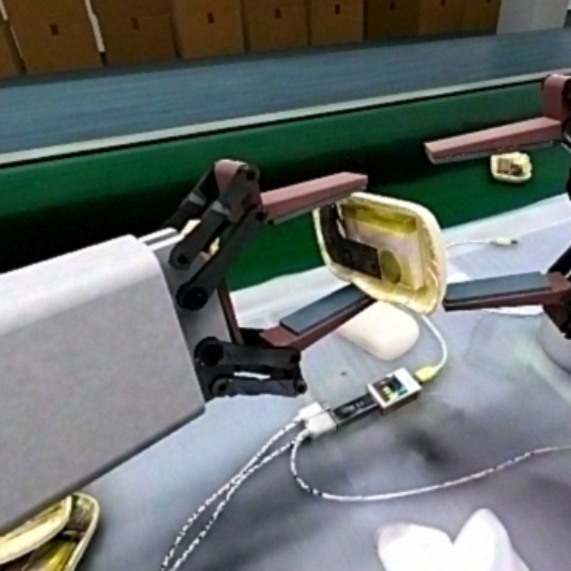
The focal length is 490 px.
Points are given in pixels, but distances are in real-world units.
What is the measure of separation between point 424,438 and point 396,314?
0.122 meters

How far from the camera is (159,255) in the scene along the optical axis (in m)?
0.207

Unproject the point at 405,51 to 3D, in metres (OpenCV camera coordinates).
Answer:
(0.363, -0.694, 1.348)

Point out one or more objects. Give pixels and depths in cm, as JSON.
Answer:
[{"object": "cream rounded tray", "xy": [370, 235], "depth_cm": 25.5}, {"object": "small electronic display", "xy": [321, 421], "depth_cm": 39.1}]

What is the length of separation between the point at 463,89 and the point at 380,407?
92.0 centimetres

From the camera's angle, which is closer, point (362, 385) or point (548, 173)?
point (362, 385)

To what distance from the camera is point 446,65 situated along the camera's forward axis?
3.990 ft

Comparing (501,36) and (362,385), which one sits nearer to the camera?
(362,385)

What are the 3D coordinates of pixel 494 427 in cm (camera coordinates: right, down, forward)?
(16.8, 11.0, 38.3)

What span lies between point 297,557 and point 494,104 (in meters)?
0.984

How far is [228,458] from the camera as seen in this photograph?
1.271 ft

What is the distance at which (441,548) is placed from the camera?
1.050 ft

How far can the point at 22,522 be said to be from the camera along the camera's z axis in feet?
0.660

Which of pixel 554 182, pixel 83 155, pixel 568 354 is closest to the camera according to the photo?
pixel 568 354

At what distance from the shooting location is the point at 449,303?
0.267 meters

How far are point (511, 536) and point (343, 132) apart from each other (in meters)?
0.740

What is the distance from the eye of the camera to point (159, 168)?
81.7cm

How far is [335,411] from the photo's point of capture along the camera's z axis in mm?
396
